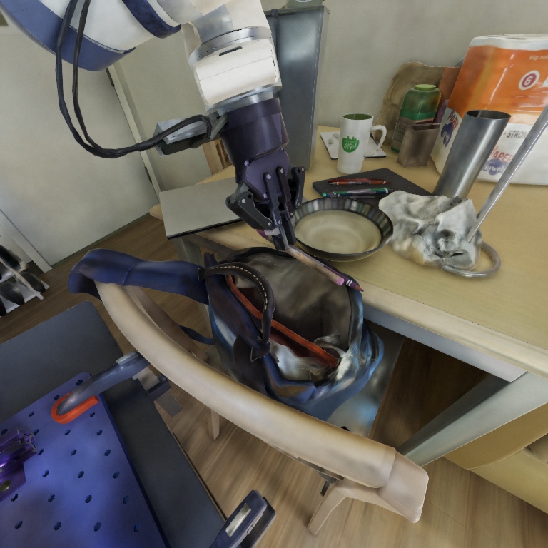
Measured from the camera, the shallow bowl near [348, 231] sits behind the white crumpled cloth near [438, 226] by 0.092 m.
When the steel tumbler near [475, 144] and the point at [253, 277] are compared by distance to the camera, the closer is the point at [253, 277].
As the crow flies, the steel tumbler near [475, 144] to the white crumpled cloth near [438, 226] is 0.229 m.
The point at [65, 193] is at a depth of 1.618 m.
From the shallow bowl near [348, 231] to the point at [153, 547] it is 0.530 m.
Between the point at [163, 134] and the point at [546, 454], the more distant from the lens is the point at [546, 454].
